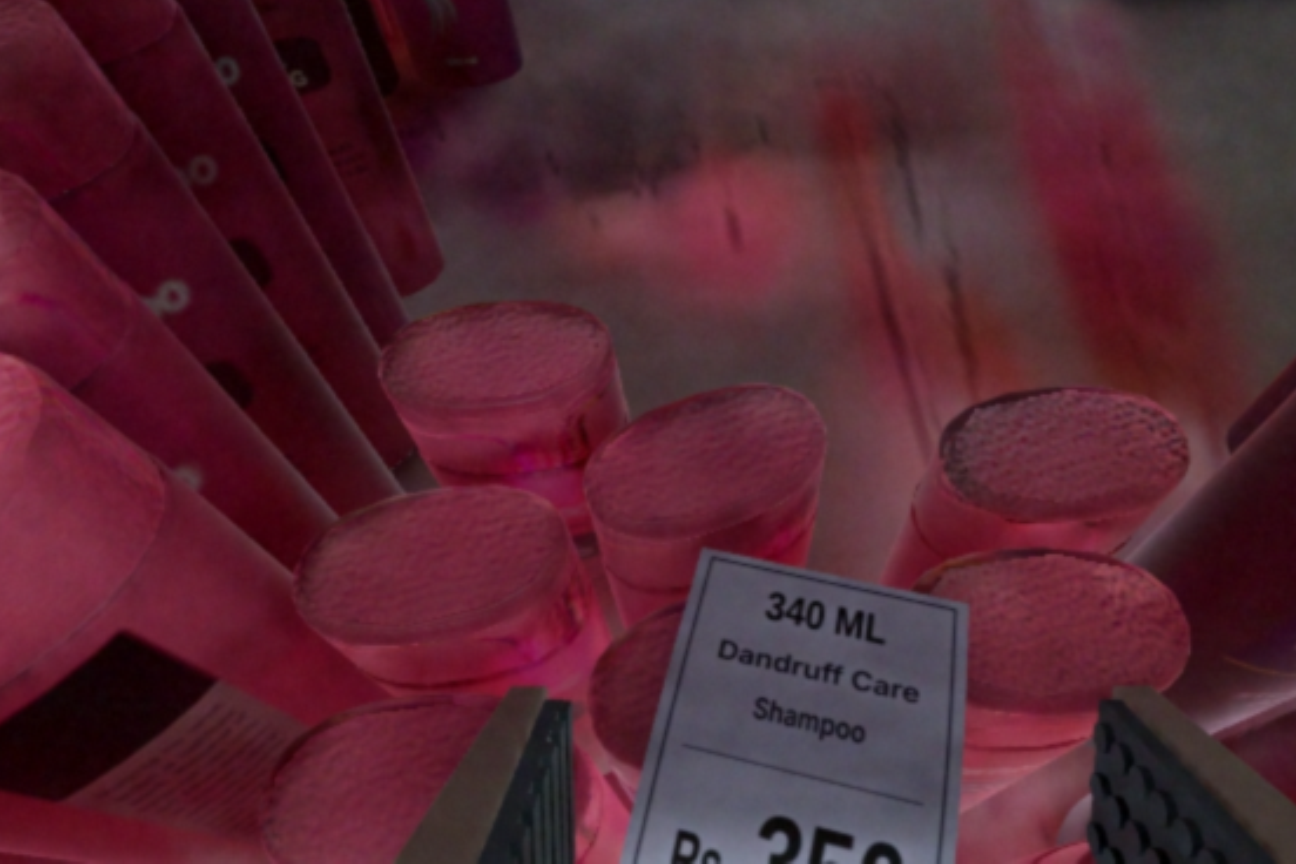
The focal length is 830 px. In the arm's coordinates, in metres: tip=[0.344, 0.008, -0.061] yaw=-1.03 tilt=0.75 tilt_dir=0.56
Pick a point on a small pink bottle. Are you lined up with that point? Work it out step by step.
Small pink bottle: at (733, 496)
Spot straight below the gripper: (817, 765)
Gap right in the image ≈ -0.010 m
Gap up in the image ≈ 0.040 m
Image right, in the arm's axes = (cos(yaw), sin(yaw)) = (cos(-1.03), sin(-1.03)) = (0.515, -0.857)
Image up, in the arm's axes = (-sin(yaw), cos(yaw)) = (0.857, 0.515)
Move = gap right * image right + gap up * image up = -0.010 * (0.515, -0.857) + 0.040 * (0.857, 0.515) = (0.029, 0.029) m
Target = tip + move = (0.344, 0.008) + (0.029, 0.029) = (0.373, 0.037) m
Distance to move = sqrt(0.029^2 + 0.029^2) = 0.041 m
Lined up (within 0.02 m)? 0.041 >= 0.02, so no
